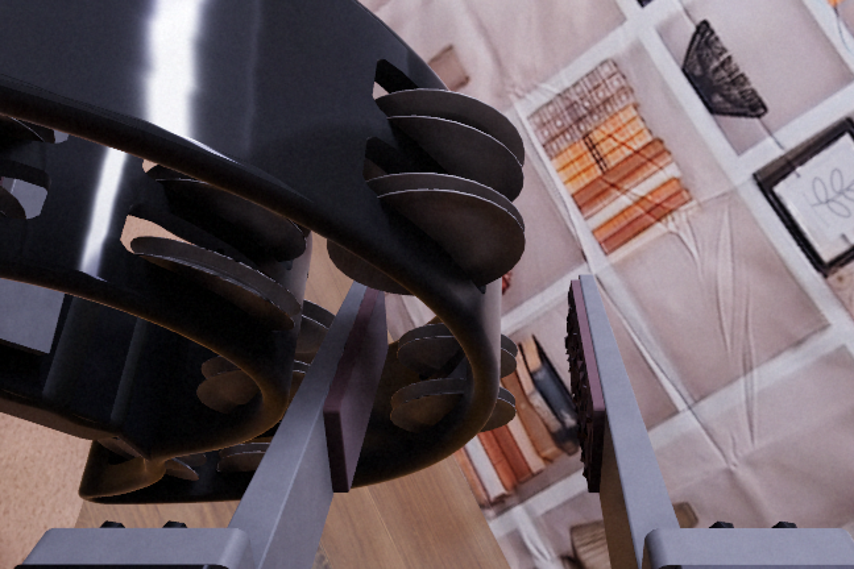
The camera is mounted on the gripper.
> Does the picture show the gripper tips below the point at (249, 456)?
No.
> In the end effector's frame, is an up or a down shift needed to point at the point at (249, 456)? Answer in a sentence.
In the end effector's frame, pointing straight at the point at (249, 456) requires the gripper to move down.
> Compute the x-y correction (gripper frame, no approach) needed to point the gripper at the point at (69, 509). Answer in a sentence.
The planar move that aligns the end effector with the point at (69, 509) is 0.222 metres left and 0.194 metres down.
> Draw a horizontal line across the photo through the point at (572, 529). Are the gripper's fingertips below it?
No.
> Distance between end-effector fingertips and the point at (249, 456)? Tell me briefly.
Distance from the fingertips to the point at (249, 456): 0.123 metres.
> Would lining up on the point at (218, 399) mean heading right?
No.
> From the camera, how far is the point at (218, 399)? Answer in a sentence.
As far as I can tell, the point at (218, 399) is 0.209 metres from the camera.
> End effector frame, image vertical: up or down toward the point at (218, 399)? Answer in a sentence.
For the jaws to point directly at the point at (218, 399), the camera frame direction is down.
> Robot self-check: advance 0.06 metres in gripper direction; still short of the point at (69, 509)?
Yes.
